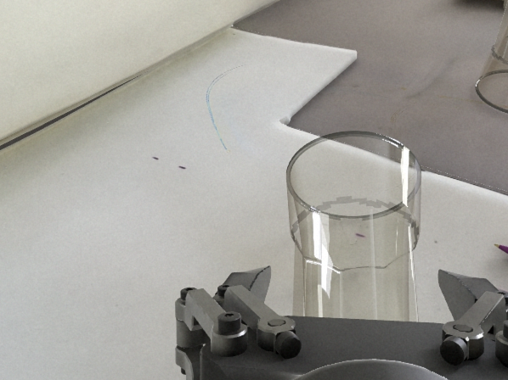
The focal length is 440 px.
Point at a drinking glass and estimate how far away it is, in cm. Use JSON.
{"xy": [364, 262], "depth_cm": 21.0}
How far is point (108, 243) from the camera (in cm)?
30.9
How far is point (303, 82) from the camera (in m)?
0.470
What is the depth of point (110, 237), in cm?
31.3
